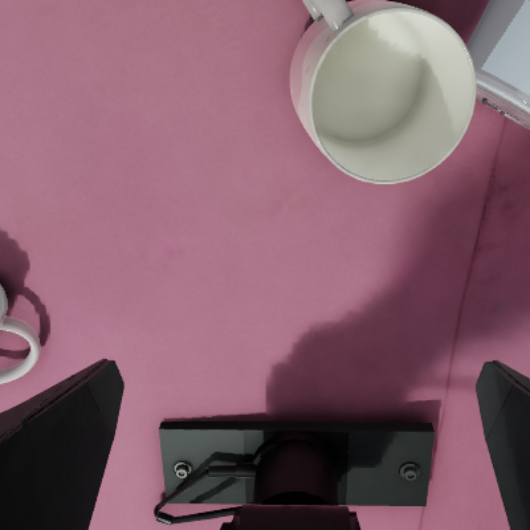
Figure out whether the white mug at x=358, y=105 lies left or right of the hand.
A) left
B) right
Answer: B) right
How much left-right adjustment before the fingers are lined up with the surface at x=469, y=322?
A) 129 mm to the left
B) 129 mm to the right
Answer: B) 129 mm to the right
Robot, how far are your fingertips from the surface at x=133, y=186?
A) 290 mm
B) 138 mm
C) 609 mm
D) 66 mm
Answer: A) 290 mm
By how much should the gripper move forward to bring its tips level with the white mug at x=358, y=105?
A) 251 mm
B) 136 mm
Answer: A) 251 mm
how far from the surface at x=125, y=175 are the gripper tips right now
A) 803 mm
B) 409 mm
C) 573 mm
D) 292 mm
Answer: D) 292 mm
